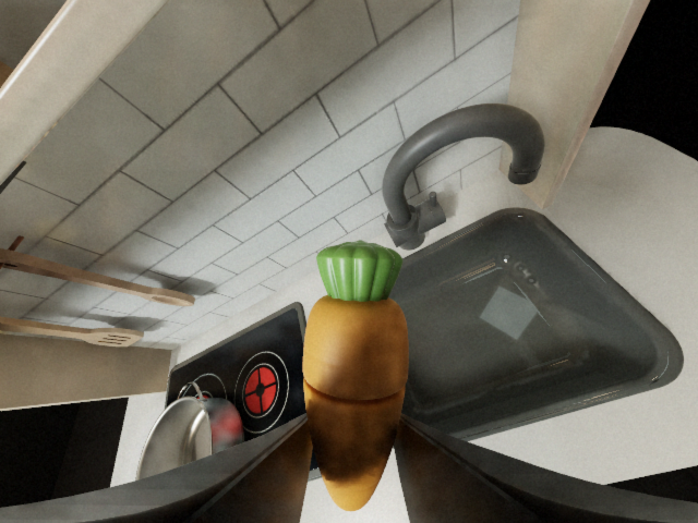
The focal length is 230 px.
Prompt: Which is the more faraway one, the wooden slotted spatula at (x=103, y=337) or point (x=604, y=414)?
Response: wooden slotted spatula at (x=103, y=337)

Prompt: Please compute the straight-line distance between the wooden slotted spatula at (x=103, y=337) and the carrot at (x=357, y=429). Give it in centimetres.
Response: 38.3

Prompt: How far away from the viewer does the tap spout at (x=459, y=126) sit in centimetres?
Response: 15.1

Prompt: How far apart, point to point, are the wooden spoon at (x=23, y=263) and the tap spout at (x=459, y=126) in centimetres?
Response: 33.5

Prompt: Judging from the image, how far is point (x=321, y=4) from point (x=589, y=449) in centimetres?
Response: 33.4

